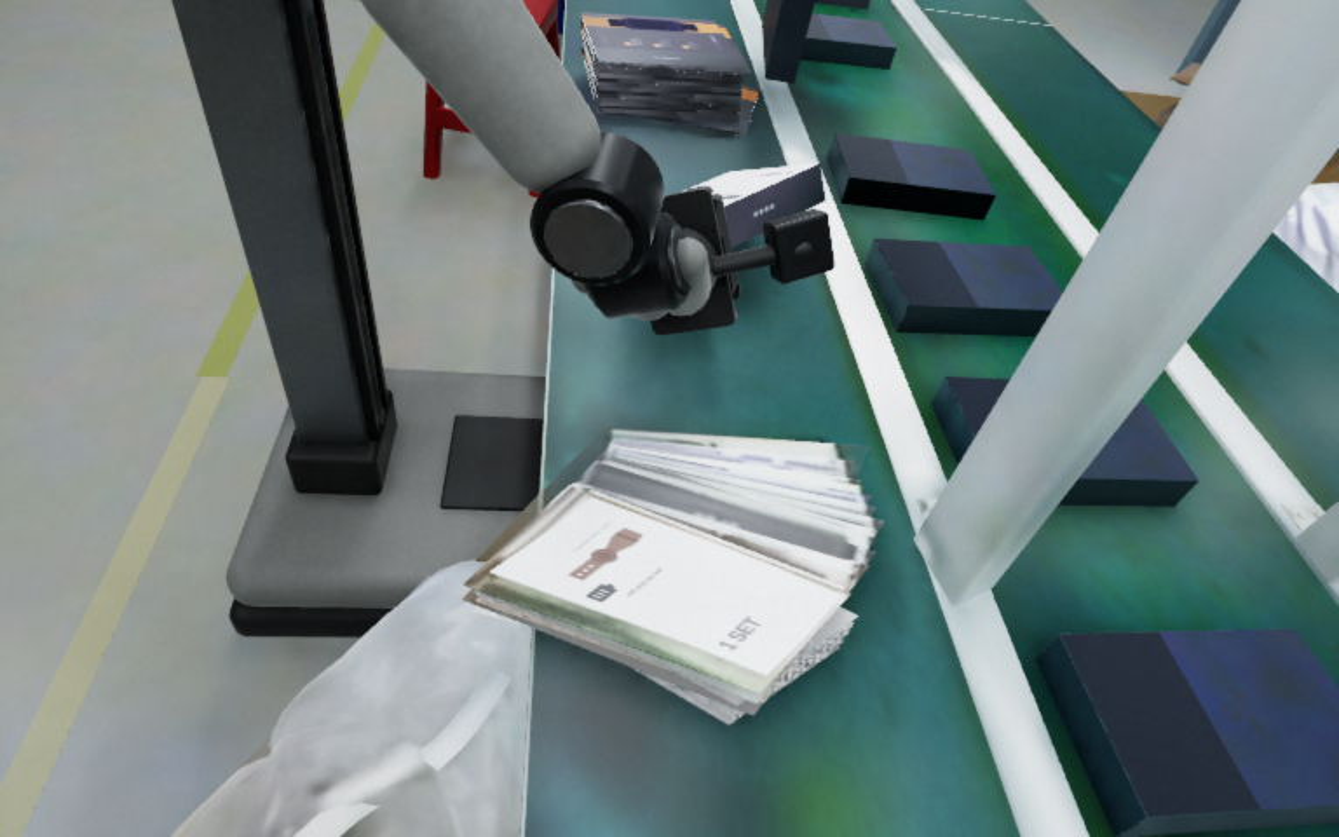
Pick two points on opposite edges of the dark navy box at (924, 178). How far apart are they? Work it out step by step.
Real size ≈ 18.4 cm
Endpoints: (830, 167), (991, 187)
Size in the image = √((991 − 830)² + (187 − 167)²) = 162 px
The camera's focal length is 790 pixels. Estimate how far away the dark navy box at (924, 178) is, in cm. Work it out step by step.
Depth = focal length × real size / size in the image = 790 × 18.4 / 162 = 89.7 cm
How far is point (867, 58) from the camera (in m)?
1.19
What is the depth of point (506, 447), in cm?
132.7
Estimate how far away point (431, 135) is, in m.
2.18
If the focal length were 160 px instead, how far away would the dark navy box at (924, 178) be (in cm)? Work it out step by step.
Depth = focal length × real size / size in the image = 160 × 18.4 / 162 = 18.2 cm
